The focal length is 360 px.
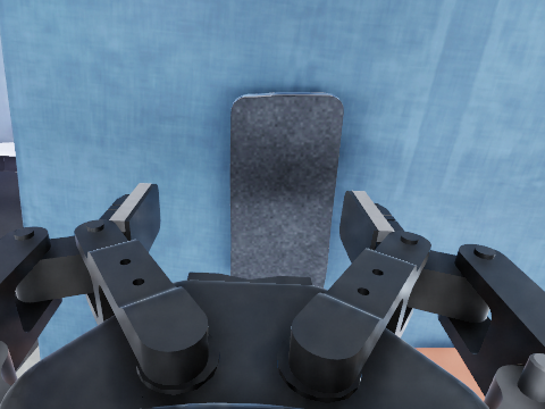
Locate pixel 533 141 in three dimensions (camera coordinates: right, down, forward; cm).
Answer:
(13.5, -3.3, 20.3)

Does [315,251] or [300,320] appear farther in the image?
[315,251]

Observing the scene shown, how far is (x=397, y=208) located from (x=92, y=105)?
18.3 centimetres

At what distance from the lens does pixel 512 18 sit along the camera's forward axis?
183mm

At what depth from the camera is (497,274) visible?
9.8 centimetres

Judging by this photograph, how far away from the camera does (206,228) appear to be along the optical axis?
22.1 cm

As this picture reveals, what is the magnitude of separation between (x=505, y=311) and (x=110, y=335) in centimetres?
8.5

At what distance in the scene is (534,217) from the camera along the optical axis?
8.59 inches

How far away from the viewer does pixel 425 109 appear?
0.197 metres

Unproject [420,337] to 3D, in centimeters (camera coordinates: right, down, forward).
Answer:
(9.6, 8.7, 24.8)

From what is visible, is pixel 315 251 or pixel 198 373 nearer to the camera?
pixel 198 373

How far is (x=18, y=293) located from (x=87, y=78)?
0.438ft

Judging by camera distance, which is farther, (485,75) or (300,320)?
(485,75)

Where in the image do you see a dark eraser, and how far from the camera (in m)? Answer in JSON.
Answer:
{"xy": [287, 208], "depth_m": 0.190}

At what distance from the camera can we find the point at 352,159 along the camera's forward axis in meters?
0.206

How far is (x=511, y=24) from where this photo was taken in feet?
0.602

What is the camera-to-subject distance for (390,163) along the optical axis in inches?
8.14
